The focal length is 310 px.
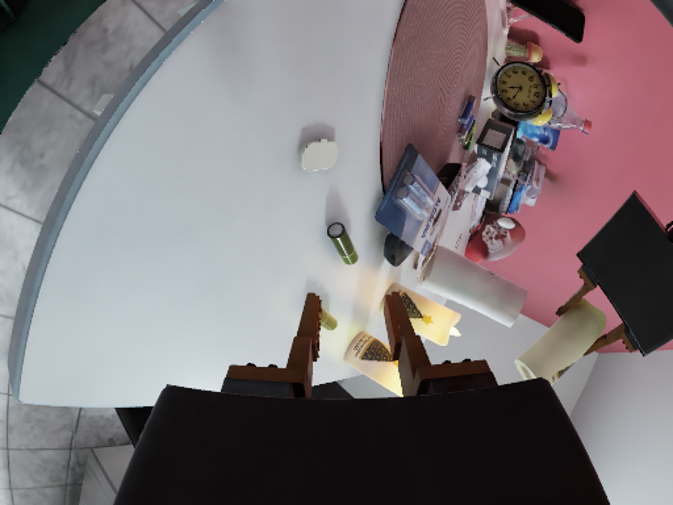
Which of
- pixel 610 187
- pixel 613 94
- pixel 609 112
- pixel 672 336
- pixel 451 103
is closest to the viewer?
pixel 672 336

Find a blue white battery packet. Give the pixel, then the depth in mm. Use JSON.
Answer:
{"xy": [409, 228], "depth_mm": 320}

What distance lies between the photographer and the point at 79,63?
18.92 inches

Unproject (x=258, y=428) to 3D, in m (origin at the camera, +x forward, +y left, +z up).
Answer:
(0.073, 0.022, -0.048)

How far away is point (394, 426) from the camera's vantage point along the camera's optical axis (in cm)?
7.4

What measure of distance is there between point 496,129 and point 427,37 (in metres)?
0.44

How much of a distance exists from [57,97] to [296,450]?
0.93 m

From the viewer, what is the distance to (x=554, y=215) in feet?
3.50

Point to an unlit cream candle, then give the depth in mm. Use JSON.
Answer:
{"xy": [582, 326], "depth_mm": 244}

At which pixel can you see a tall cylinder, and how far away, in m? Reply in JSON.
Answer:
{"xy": [452, 268], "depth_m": 0.526}

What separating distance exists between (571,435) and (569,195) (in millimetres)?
1181

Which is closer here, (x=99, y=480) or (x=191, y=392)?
(x=191, y=392)

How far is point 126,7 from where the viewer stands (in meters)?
0.49

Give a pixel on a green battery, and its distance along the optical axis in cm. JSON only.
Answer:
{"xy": [347, 251], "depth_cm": 24.3}

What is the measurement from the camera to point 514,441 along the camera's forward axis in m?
0.06

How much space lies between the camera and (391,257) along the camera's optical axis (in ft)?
1.07

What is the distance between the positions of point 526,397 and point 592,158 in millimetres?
990

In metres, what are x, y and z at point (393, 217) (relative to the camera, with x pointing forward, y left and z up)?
(0.296, -0.056, 0.034)

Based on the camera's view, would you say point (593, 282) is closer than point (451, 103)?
Yes

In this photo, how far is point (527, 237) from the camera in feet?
4.55

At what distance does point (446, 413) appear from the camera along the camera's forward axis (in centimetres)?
7.6
